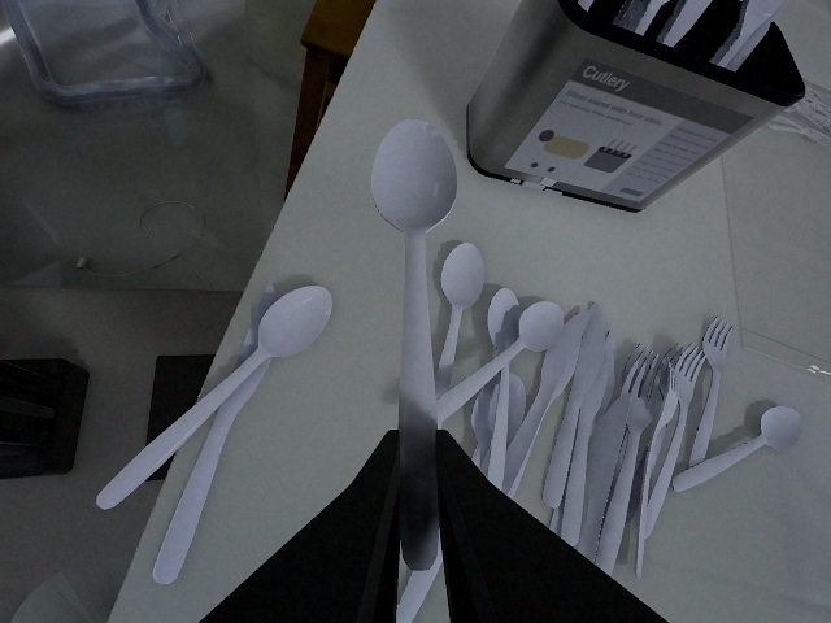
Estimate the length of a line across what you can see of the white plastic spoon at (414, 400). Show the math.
Real span ~ 15.1 cm
Endpoints: (414, 119), (414, 570)
Span in pixels = 570 - 119 = 451 px
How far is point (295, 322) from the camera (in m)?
0.239
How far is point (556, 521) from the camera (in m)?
0.245
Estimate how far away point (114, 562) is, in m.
0.250
